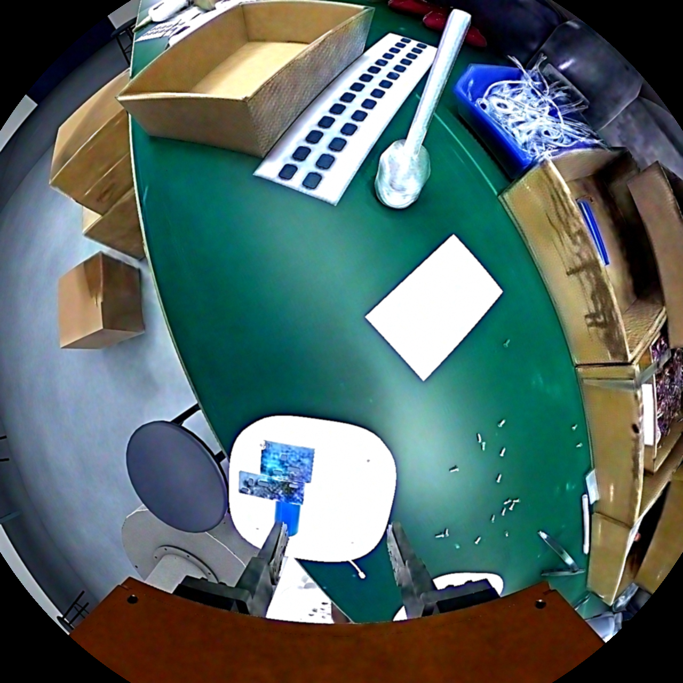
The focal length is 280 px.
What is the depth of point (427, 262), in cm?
18.8
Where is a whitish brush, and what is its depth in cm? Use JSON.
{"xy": [409, 180], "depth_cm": 15.0}
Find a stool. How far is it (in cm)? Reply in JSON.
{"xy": [198, 480], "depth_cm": 50.3}
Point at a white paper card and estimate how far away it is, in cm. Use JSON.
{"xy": [414, 328], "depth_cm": 18.7}
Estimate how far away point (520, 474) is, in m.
0.186
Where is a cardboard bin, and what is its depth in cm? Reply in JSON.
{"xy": [610, 454], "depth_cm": 16.0}
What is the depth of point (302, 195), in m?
0.192
